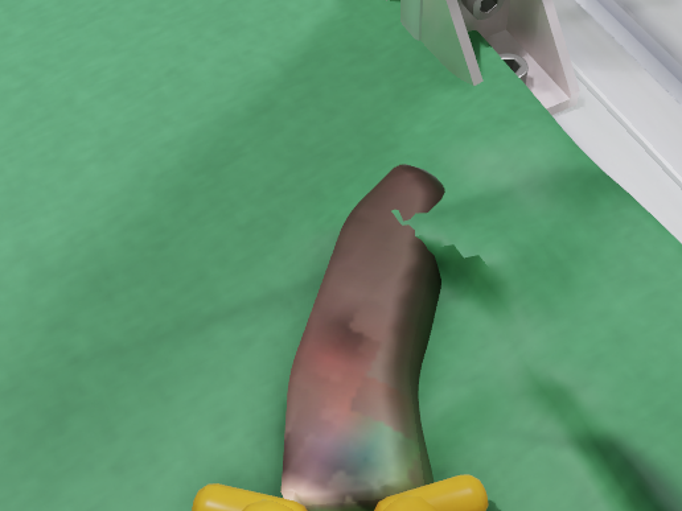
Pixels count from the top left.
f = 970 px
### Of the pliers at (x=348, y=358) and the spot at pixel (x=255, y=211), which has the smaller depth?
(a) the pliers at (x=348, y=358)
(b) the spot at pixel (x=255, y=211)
a

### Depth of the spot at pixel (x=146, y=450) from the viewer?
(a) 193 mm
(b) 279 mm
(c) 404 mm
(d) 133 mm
a

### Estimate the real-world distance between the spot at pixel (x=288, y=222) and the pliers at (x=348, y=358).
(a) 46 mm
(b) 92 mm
a

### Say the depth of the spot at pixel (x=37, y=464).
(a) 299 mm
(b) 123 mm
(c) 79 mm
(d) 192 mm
d

